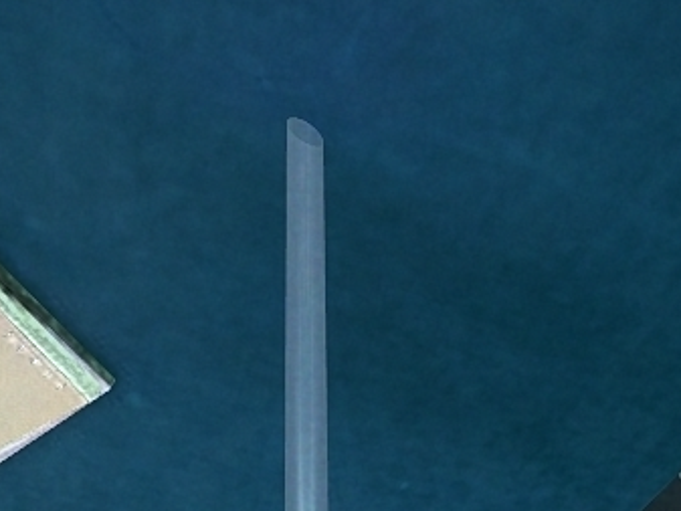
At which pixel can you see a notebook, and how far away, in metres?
(47, 320), 0.289 metres

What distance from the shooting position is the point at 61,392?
0.956 ft

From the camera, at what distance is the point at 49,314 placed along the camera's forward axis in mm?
293

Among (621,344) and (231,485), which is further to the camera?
(231,485)

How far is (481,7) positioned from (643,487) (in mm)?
326

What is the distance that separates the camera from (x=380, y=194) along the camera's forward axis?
0.262m

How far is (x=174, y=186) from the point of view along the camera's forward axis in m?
0.263

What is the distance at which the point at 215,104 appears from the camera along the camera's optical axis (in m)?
0.248

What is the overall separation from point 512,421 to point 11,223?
0.336 metres

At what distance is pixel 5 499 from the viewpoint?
35.8 centimetres

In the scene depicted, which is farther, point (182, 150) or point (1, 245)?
point (1, 245)

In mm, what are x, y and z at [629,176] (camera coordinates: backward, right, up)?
(-257, 145, 38)

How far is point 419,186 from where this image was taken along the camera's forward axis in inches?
10.25

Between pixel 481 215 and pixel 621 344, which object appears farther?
pixel 621 344

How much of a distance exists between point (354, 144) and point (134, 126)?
0.115 metres

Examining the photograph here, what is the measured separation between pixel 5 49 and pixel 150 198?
0.097 meters

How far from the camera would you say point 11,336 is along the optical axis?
0.909ft

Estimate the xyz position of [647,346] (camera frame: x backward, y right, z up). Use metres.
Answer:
(-0.291, 0.181, -0.055)
